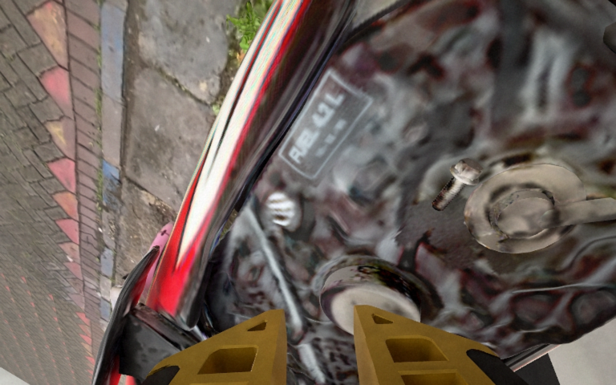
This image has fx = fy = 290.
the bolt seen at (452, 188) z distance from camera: 14 centimeters
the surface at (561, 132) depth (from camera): 12 centimeters
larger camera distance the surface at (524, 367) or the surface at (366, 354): the surface at (524, 367)
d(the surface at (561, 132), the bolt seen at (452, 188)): 5 centimeters
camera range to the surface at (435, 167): 14 centimeters
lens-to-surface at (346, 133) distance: 14 centimeters
